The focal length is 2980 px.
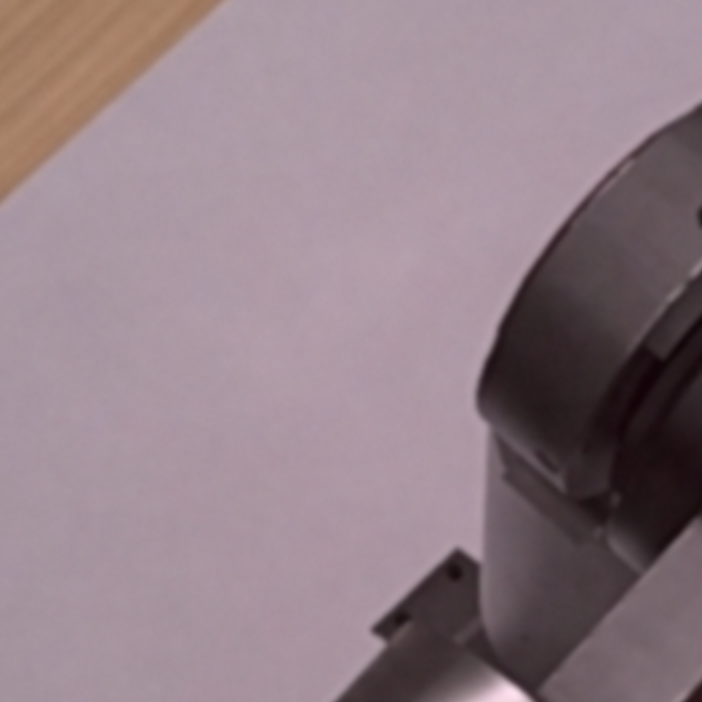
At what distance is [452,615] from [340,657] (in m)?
0.30

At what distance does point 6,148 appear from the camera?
1.12 meters

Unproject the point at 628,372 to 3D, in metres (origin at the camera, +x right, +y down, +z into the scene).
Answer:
(0.037, 0.003, 0.401)

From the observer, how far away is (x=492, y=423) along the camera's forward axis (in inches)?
16.64

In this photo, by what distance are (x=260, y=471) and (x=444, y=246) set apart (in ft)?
0.34

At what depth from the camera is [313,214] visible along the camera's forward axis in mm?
1045

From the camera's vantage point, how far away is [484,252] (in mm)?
1018

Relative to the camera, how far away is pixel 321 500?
3.200 ft

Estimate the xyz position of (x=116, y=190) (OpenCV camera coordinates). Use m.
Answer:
(-0.084, -0.057, 1.072)

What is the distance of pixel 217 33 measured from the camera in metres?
1.10

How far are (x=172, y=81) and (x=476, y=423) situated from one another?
0.657 ft

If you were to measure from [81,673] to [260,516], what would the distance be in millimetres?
78

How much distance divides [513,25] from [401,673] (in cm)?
70.3

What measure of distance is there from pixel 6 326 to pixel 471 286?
0.545 feet

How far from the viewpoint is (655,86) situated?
1.04 metres

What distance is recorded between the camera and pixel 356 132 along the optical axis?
106.2 centimetres

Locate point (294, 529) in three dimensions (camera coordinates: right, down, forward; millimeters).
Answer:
(-18, 58, 971)

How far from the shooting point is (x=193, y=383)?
1.01 metres
